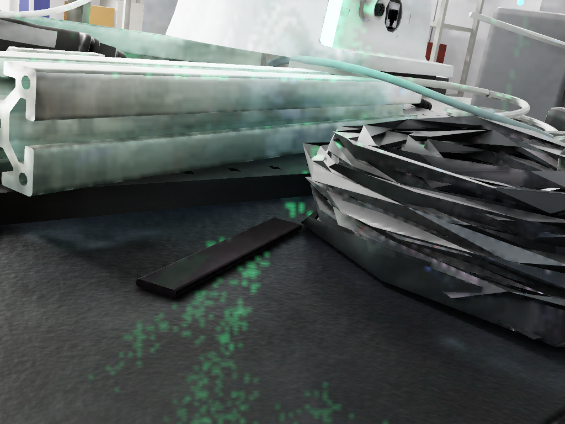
Compute the depth of the flat black strip at pixel (250,245) in camera coordinates. 8.6 inches
How far is the flat black strip at pixel (250,245) located from the spot at (345,168)? 1.6 inches
How far off is the spot at (110,253) from the spot at (16,401)? 3.2 inches
Looking at this photo, is the spot at (345,168) farther from the camera than the spot at (32,260)? (Y/N) Y
please estimate depth for the spot at (16,401) 4.8 inches
Say the depth of the spot at (331,19). 15.3 inches
In this picture, how far from the camera is the spot at (315,10)? 15.2 inches
Find the depth of the spot at (6,174). 8.1 inches
